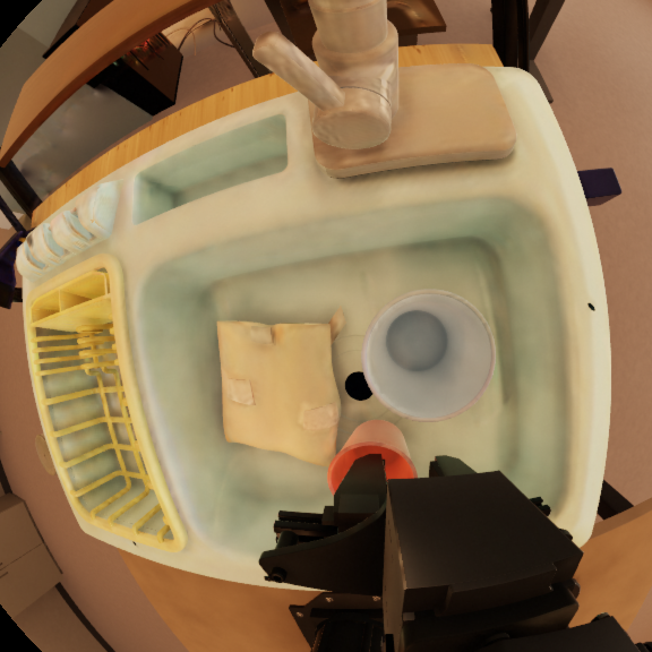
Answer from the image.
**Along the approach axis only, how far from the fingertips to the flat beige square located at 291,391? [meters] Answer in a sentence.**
Ignoring sideways offset, the flat beige square located at 291,391 is ahead of the fingertips along the approach axis by 0.034 meters.

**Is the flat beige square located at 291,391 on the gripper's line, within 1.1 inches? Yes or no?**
No

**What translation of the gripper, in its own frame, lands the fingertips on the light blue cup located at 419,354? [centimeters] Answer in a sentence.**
Measured from the fingertips in the gripper's own frame, the light blue cup located at 419,354 lies 1.2 centimeters to the right, 5.2 centimeters up and 4.4 centimeters forward.

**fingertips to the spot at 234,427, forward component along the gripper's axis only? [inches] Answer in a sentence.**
The spot at 234,427 lies ahead of the gripper tips, along the gripper axis, by 1.6 inches.

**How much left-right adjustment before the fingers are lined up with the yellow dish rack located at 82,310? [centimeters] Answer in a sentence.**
The TCP must translate sideways to align with the yellow dish rack located at 82,310, by 19.2 centimeters to the left.

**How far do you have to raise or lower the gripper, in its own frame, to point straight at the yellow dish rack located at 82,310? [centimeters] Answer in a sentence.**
The up/down move of the end effector in its own frame that lines it up with the yellow dish rack located at 82,310 is 8.0 centimeters up.

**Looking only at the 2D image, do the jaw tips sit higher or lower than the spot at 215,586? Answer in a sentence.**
In the 2D image, the jaw tips appear higher than the spot at 215,586.

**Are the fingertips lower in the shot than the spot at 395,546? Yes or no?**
No.

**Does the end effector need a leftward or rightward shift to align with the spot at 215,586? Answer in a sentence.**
For alignment with the spot at 215,586, the direction of travel is left.

